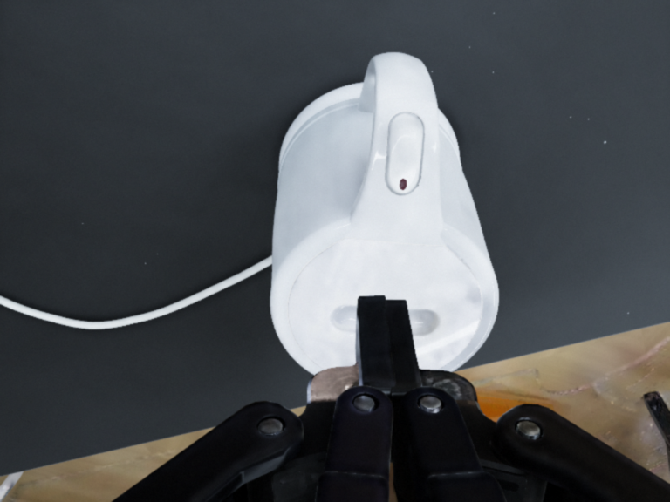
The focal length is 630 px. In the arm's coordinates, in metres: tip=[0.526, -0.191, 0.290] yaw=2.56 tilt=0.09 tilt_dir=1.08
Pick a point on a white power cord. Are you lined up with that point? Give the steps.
White power cord: pixel (159, 312)
Where the gripper would land: (349, 25)
Gap right in the image ≈ -0.165 m
Gap up in the image ≈ -0.245 m
Image right, in the arm's axes = (cos(yaw), sin(yaw)) = (cos(2.56), sin(2.56)) = (-0.836, 0.549)
Image up, in the arm's axes = (-sin(yaw), cos(yaw)) = (-0.549, -0.836)
Move = gap right × image right + gap up × image up = -0.165 × (-0.836, 0.549) + (-0.245) × (-0.549, -0.836) = (0.272, 0.114) m
Target = tip + move = (0.526, -0.191) + (0.272, 0.114) = (0.798, -0.077) m
Distance to move = √(0.272² + 0.114²) = 0.295 m
Lined up (within 0.02 m)? 0.295 ≥ 0.02, so no
